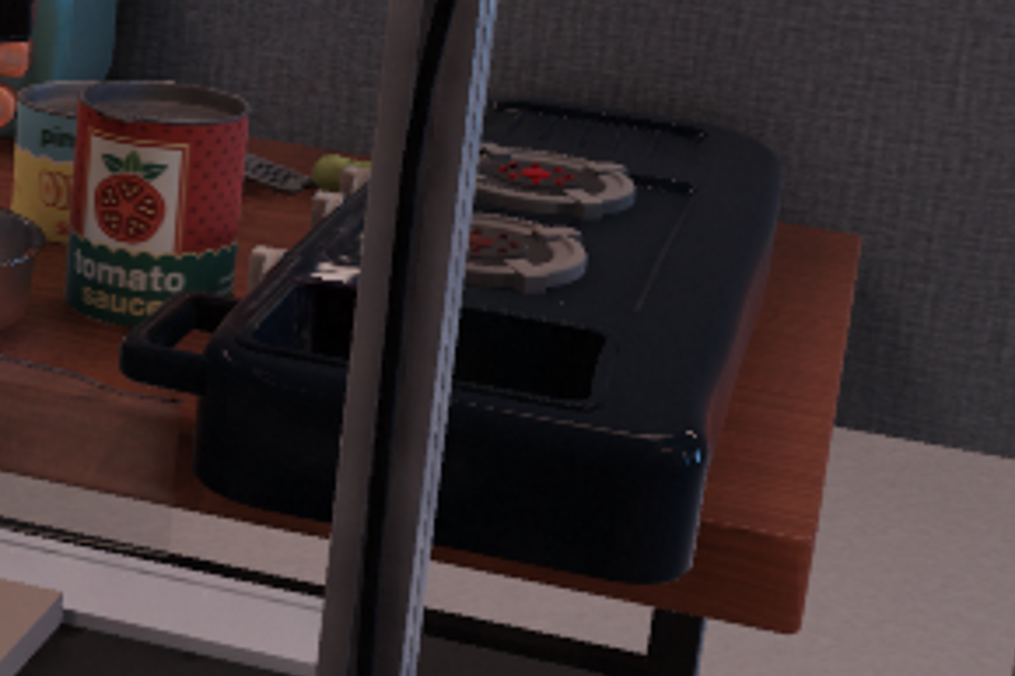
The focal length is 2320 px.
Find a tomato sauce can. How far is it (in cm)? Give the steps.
Pixel: (138, 225)
Edge pixels: (70, 199), (240, 211)
Span in the image = sqrt((240 - 70)^2 + (211 - 199)^2) = 170 px
Actual span: about 6.4 cm
Distance from the camera = focal length * actual span / span in the image = 2320 * 6.4 / 170 = 87.3 cm
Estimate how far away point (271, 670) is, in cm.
62.5
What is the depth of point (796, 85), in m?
1.09
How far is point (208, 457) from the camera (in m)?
0.72
